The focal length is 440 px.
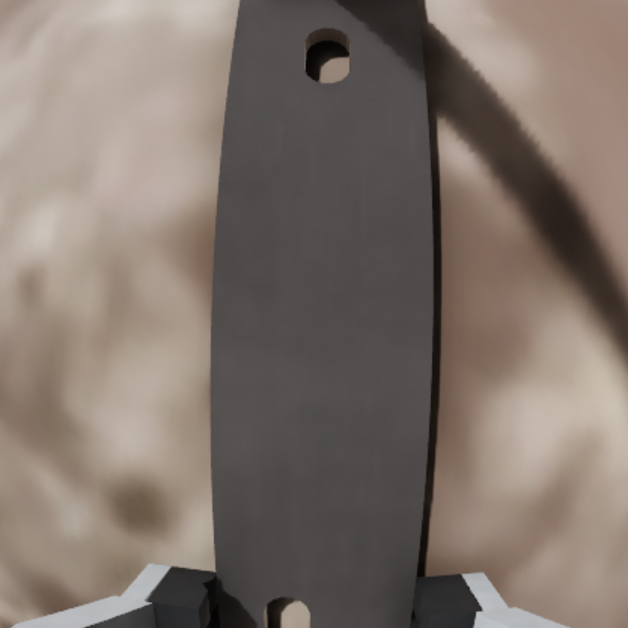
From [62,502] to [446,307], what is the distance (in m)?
0.089

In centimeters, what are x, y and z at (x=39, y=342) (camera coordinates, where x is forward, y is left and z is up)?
(8.1, 5.8, -0.5)

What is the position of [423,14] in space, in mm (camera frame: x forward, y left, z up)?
(86, -25, 71)

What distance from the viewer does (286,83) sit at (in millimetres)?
79

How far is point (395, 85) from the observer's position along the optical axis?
7.9 cm

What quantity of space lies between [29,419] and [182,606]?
52 millimetres

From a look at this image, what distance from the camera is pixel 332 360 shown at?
2.95 inches

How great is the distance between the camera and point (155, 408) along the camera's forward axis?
8.0cm

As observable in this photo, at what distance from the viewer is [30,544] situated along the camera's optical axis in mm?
79

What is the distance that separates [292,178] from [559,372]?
2.50 inches

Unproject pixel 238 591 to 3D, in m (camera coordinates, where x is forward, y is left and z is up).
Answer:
(0.072, 0.015, -0.052)

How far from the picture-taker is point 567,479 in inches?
3.03

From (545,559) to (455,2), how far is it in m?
0.130

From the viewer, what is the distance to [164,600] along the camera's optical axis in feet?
0.199

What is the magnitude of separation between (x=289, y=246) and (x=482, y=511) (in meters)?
0.063

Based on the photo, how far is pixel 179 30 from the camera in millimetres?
86

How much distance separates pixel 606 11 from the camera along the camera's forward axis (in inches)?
3.39

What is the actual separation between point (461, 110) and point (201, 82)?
0.055m
